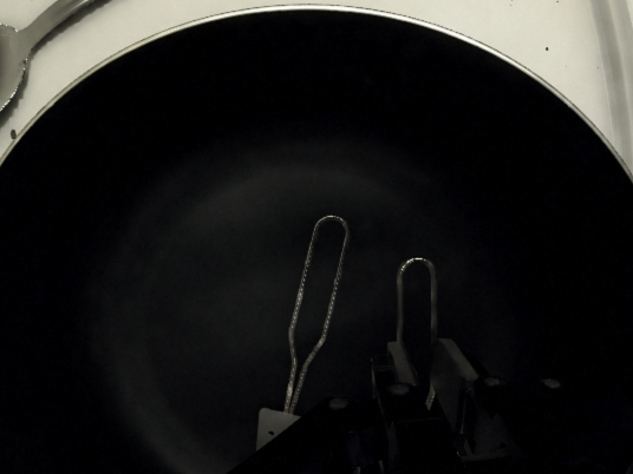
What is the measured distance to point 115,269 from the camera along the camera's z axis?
0.188 metres

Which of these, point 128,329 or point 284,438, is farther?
point 128,329

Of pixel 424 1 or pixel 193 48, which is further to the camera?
pixel 424 1

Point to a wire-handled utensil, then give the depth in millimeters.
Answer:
(398, 307), 152 millimeters

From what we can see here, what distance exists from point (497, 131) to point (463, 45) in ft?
0.164

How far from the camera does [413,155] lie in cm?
18.0

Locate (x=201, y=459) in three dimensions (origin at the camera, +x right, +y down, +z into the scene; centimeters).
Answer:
(-6.7, 12.5, 20.8)

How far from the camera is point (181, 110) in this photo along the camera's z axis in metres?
0.141

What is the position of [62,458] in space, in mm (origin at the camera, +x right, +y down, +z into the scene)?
(-115, 95, 143)

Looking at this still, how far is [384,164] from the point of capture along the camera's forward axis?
18.5cm

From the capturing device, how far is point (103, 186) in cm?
15.4

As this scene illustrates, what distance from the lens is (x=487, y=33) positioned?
0.178 meters

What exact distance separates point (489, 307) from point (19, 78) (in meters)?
0.277

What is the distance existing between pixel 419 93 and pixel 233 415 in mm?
179

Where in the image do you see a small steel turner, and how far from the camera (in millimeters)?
[284, 421], 202 millimeters

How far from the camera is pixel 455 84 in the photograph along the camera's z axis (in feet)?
0.363

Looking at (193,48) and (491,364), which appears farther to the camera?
(491,364)

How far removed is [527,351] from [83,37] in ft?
0.921

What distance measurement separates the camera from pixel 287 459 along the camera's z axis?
8.4 cm
